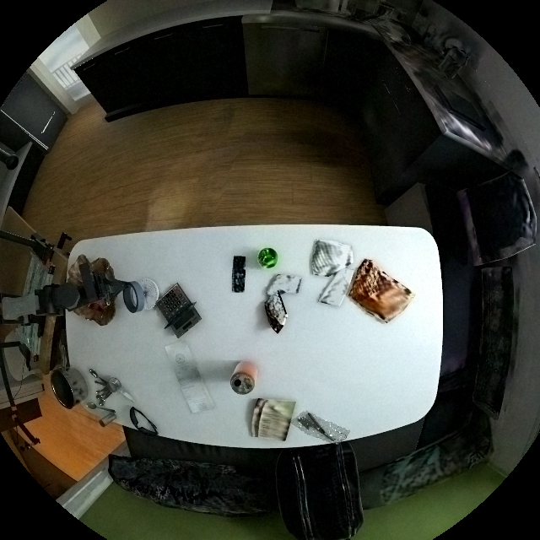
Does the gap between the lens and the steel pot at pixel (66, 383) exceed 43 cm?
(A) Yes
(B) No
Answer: (A)
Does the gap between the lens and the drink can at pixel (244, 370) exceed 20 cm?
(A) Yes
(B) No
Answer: (A)
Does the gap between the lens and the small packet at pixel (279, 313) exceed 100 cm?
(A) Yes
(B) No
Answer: (B)
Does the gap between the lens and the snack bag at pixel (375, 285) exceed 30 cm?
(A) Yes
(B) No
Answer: (A)
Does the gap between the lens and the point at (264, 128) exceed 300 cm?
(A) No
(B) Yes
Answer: (A)
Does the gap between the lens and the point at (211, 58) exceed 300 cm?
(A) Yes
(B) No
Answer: (B)
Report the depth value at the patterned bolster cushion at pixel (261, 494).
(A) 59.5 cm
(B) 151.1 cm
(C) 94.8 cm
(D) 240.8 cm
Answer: (A)
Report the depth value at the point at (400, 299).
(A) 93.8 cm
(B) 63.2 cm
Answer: (B)
